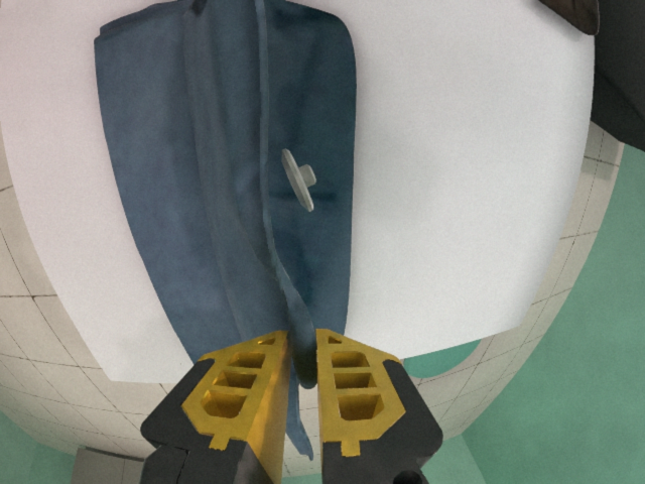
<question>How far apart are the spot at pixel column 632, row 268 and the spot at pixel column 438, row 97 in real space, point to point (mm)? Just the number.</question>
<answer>1387</answer>
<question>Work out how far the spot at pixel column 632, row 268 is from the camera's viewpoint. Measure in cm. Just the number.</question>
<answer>68.3</answer>
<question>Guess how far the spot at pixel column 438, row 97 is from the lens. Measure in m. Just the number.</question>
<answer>0.193</answer>
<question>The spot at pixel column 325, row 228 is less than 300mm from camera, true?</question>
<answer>yes</answer>
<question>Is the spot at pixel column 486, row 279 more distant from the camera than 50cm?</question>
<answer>no</answer>
